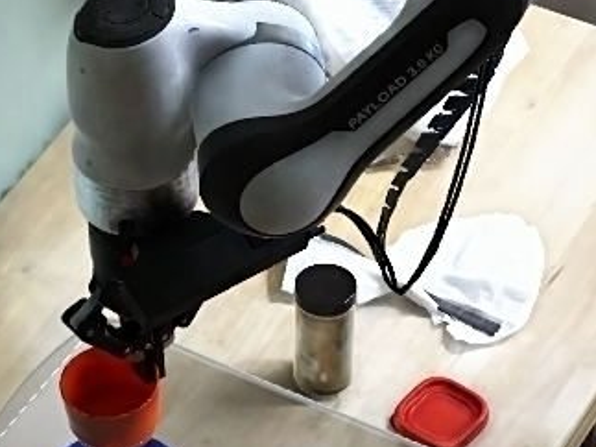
**What's the distance to the red lid at pixel column 434, row 425 from the camera position?**
9.4 feet

**Depth reading at the white napkin at pixel column 491, row 248?**
9.8 feet

**how far away is the orange cup at pixel column 117, row 403 from the camera in this shot**
8.9 feet

**Which is farther out, the point at column 21, row 174 or the point at column 113, row 253?**
The point at column 21, row 174

**depth of the point at column 543, row 239**
9.9 feet

**How much distance separates the camera from the point at column 159, row 165?**
8.2 feet

**Measure the red lid at pixel column 434, row 425 to the orange cup at pixel column 117, row 403, straight line.**
1.0 feet

